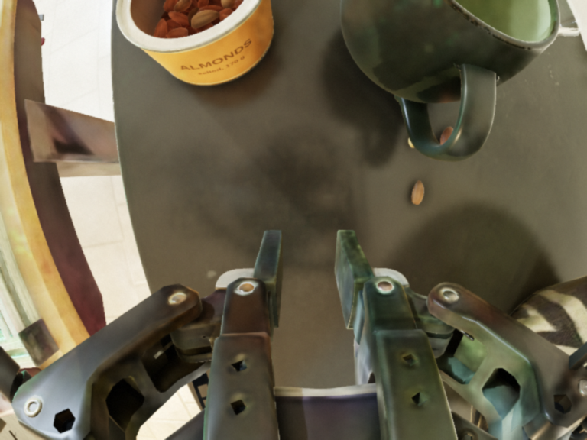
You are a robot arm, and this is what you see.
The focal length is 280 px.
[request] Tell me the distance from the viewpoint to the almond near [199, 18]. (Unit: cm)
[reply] Somewhere near 13.5 centimeters.
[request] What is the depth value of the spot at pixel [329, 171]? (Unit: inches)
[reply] That's 7.2 inches.
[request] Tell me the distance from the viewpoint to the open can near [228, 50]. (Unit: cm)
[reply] Around 13.0 centimeters.
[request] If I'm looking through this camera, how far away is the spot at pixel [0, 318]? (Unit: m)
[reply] About 0.169 meters.
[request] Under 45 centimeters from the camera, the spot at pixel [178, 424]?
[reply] no
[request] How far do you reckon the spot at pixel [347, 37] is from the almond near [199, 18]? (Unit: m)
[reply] Somewhere around 0.089 meters.
